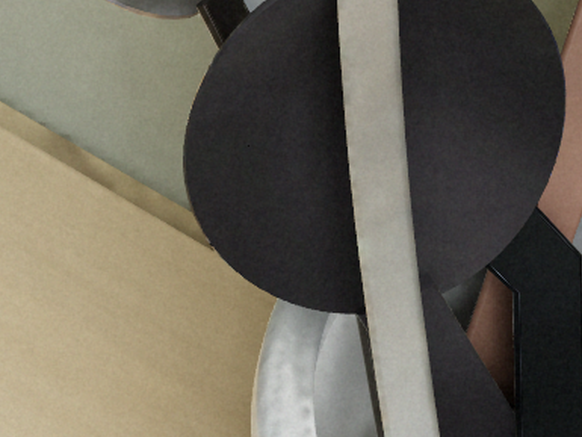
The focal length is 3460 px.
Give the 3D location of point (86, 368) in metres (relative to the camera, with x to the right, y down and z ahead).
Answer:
(-0.047, 0.035, 0.803)

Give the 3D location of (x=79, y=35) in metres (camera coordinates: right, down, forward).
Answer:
(-0.050, -0.043, 0.816)

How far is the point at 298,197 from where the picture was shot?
1.869 feet

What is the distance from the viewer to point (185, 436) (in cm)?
79.6

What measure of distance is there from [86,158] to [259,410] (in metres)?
0.256

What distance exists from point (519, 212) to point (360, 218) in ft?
0.151

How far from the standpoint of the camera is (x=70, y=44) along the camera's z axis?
0.821m

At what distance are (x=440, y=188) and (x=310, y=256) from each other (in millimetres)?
25

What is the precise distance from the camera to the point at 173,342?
811mm

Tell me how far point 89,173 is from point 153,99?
33 mm

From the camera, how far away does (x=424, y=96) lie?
1.836 feet

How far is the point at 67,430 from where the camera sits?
31.20 inches

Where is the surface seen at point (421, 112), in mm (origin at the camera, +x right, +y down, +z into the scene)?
(21, -17, 563)

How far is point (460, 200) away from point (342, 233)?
21mm

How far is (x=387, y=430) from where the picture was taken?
1.866 feet

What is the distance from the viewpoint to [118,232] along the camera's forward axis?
0.827 meters

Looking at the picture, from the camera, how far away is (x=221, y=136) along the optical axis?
546mm
